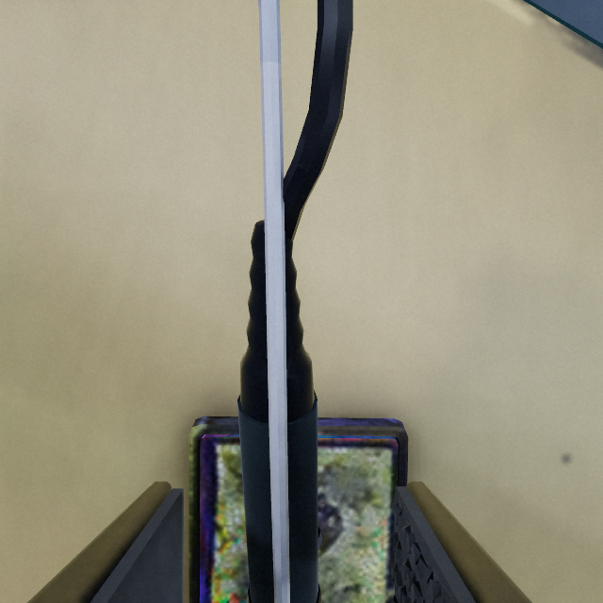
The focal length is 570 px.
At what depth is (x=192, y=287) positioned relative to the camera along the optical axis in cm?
19.4

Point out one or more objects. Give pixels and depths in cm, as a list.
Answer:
- black cable (305, 155): 7.3 cm

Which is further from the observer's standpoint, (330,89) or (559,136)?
(559,136)

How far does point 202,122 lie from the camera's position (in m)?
0.191

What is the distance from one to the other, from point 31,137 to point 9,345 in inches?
2.79

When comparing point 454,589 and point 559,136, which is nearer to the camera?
point 454,589

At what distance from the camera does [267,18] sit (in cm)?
7.5

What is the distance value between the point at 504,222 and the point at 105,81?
0.142 meters

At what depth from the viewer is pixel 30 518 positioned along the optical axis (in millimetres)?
199

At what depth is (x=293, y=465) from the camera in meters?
0.098

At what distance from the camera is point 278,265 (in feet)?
0.261

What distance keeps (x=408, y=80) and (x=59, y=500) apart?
187 mm

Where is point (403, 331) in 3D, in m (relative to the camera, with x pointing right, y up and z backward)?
(0.035, -0.010, -0.195)

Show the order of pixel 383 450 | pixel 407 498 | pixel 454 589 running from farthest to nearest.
pixel 383 450, pixel 407 498, pixel 454 589

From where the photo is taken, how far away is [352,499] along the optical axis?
0.618 ft

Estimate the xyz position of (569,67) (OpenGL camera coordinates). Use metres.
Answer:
(0.089, 0.078, -0.189)

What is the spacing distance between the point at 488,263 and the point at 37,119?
159 mm

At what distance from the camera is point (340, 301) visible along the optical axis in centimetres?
19.4
